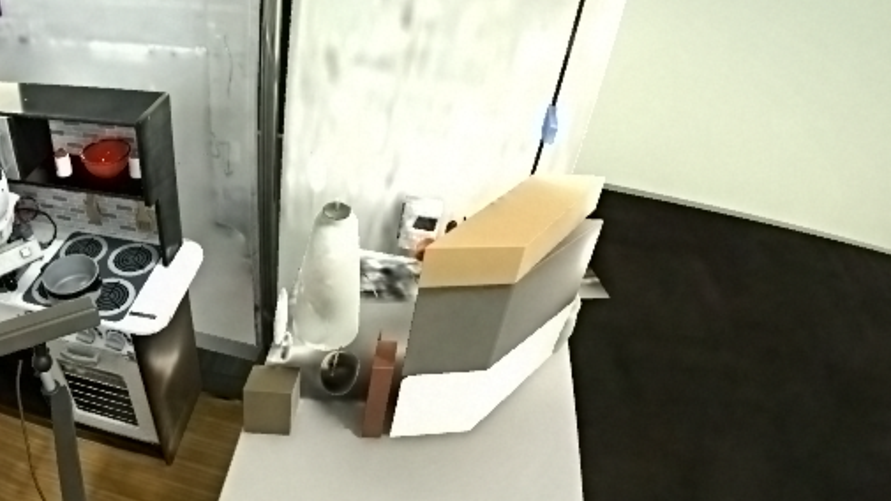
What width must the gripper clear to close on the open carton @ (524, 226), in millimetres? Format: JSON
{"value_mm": 84}
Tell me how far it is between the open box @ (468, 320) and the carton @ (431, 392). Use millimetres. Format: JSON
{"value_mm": 114}
